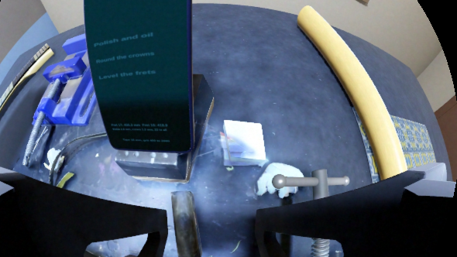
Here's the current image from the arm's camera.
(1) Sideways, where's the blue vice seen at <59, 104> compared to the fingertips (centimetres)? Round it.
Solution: left: 24 centimetres
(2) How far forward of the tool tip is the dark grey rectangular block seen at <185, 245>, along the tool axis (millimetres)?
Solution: 46 millimetres
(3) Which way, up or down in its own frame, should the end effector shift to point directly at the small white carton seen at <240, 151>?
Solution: up
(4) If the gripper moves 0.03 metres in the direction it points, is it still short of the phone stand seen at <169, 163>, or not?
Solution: yep
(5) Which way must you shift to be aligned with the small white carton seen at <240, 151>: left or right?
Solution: right
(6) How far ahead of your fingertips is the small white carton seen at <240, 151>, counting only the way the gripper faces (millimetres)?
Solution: 95 millimetres
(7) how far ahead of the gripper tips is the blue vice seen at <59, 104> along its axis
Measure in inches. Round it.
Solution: 4 inches
